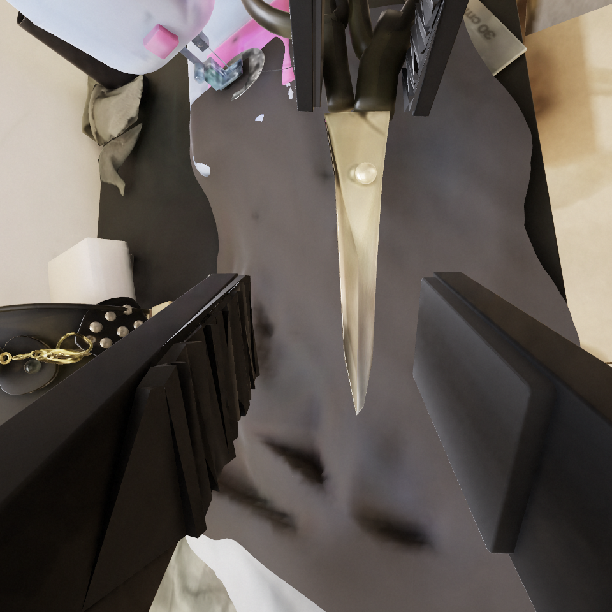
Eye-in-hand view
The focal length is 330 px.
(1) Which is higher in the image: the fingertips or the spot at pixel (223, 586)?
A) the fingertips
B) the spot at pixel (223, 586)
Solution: A)
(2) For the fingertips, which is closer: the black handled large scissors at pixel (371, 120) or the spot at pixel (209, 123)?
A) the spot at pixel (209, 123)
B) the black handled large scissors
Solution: B)
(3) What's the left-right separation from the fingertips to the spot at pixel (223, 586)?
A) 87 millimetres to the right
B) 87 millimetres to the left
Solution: B)
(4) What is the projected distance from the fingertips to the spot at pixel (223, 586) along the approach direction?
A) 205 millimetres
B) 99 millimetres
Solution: B)
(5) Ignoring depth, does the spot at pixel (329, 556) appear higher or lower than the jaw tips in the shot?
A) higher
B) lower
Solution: B)
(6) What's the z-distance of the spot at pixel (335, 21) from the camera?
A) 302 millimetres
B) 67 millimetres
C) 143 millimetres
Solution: C)
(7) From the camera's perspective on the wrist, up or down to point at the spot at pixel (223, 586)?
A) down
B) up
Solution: A)
